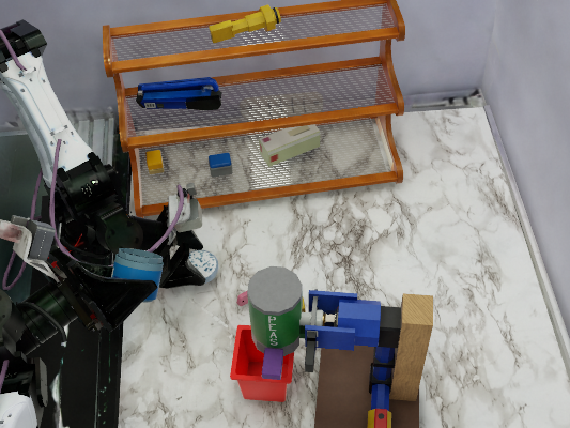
Q: Could you tell me how far apart point column 253, row 204 and point column 480, row 268 really are?
A) 2.5 ft
B) 1.4 ft
A: B
Q: Could you figure out which of the pale green box located at column 302, row 140 and the tin located at column 267, row 308 is farther away?
A) the pale green box
B) the tin
A: A
Q: Length of the straight line joining the pale green box located at column 302, row 140 and the tin located at column 267, row 308?
A) 3.0 ft
B) 1.8 ft
A: B
Q: Range to point column 357, row 287?
A) 2.0 ft
B) 3.1 ft
C) 4.6 ft
A: C
Q: Give me the depth of point column 518, row 333.
A) 4.4 ft
B) 2.3 ft
A: A
